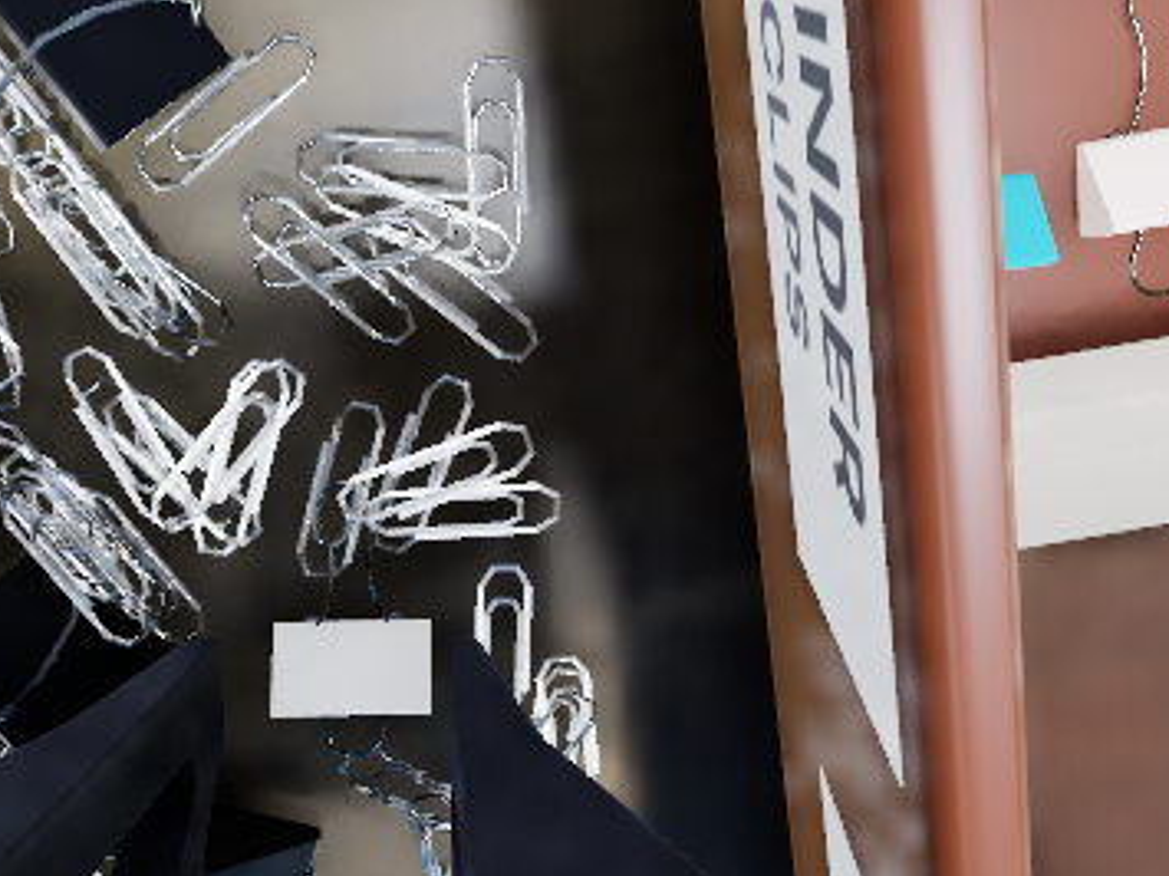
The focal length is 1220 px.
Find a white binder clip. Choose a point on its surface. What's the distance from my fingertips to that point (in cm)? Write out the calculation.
Where the fingertips would meet: pixel (337, 681), depth ≈ 15.0 cm
White binder clip: pixel (344, 676), depth ≈ 15.3 cm
Forward = object depth - fingertip depth = 15.3 - 15.0 = 0.3 cm
Right of the fingertips ≈ 0.0 cm
Down from the fingertips ≈ 0.1 cm
Total distance = sqrt(forward^2 + right^2 + down^2) = sqrt(0.3^2 + 0.0^2 + 0.1^2) = 0.3 cm
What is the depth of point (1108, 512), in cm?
13.4
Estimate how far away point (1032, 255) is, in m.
0.14
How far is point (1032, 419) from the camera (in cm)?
13.8
